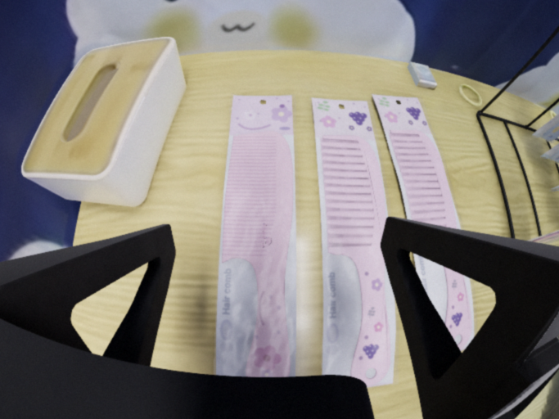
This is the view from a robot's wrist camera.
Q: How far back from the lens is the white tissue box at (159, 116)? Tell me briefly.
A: It's roughly 20.4cm from the lens.
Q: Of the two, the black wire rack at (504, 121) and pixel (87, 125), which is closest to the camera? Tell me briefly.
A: Pixel (87, 125) is closer.
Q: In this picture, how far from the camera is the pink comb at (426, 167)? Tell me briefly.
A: Around 21.8cm.
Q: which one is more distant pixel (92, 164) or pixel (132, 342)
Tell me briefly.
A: Pixel (92, 164).
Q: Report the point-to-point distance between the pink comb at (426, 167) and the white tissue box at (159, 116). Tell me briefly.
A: 24.7cm or so.
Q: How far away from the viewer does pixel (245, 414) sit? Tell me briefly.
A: That's 1.6cm.
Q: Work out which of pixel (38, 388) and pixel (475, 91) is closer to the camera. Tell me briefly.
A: It looks like pixel (38, 388) is nearer.
